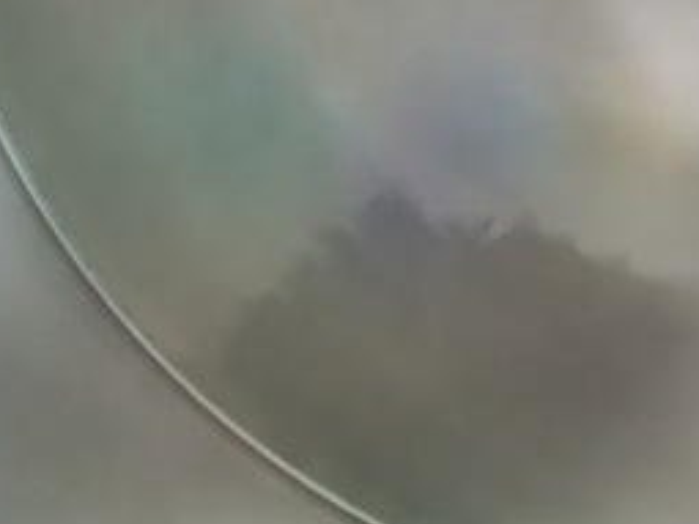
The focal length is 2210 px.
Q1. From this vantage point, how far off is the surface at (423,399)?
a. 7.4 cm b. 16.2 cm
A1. a. 7.4 cm

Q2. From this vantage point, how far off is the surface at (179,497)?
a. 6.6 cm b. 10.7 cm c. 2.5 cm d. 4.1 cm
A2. a. 6.6 cm

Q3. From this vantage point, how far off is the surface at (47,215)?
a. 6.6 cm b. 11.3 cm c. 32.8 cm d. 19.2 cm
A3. a. 6.6 cm

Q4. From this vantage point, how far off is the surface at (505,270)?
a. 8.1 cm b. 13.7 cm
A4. a. 8.1 cm

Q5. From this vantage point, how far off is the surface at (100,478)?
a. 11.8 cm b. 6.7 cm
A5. b. 6.7 cm

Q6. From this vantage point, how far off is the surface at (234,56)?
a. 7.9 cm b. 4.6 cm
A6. a. 7.9 cm

